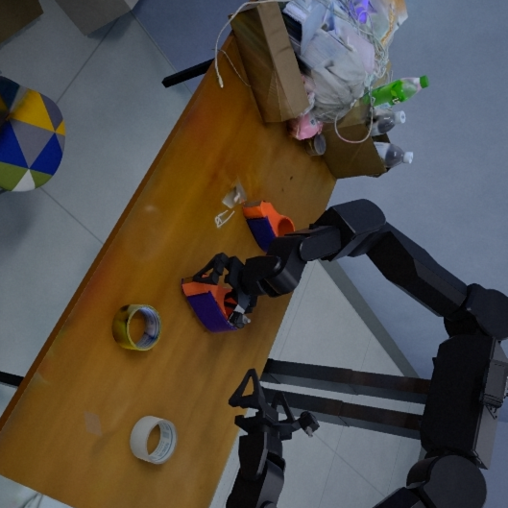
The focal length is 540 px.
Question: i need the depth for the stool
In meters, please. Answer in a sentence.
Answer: The camera is 1.22 m from the stool.

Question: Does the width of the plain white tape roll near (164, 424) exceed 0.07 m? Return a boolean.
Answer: True

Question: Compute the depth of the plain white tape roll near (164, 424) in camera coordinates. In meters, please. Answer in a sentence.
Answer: The plain white tape roll near (164, 424) sits about 1.09 m away.

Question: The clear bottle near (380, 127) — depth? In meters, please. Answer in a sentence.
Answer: It's about 1.41 m away.

